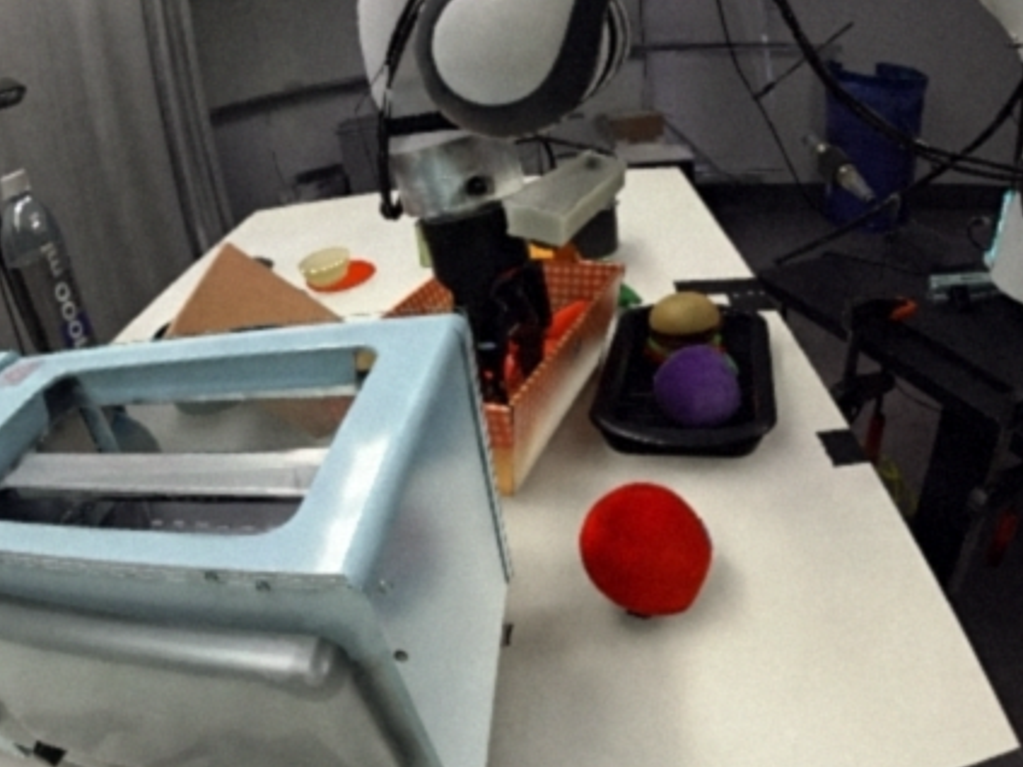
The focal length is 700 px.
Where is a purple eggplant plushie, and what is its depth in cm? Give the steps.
Location: (698, 401)
Opposite edges: (654, 387), (737, 387)
Size in pixels = 737 - 654 = 83 px
Real size ≈ 6.8 cm
Distance from the camera = focal length · real size / size in pixels = 700 · 6.8 / 83 = 57.3 cm
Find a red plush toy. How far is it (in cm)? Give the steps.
Location: (642, 536)
Opposite edges: (598, 502), (694, 598)
Size in pixels = √((694 - 598)² + (598 - 502)²) = 136 px
Real size ≈ 8.1 cm
Distance from the camera = focal length · real size / size in pixels = 700 · 8.1 / 136 = 41.7 cm
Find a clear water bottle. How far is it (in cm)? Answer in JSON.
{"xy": [68, 319], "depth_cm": 59.2}
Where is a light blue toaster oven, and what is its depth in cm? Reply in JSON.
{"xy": [261, 662], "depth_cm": 18.8}
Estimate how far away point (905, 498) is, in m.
1.621
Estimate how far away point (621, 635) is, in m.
0.415
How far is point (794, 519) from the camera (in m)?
0.494
